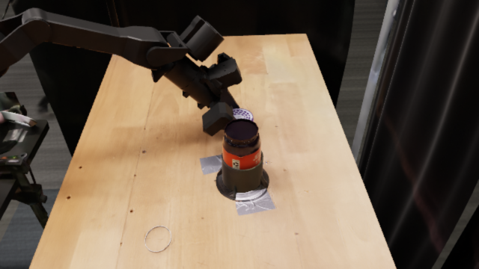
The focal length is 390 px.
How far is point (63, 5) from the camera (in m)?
1.16
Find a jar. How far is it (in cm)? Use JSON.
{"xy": [239, 146], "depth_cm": 68.1}
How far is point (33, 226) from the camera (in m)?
1.75
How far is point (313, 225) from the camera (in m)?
0.70
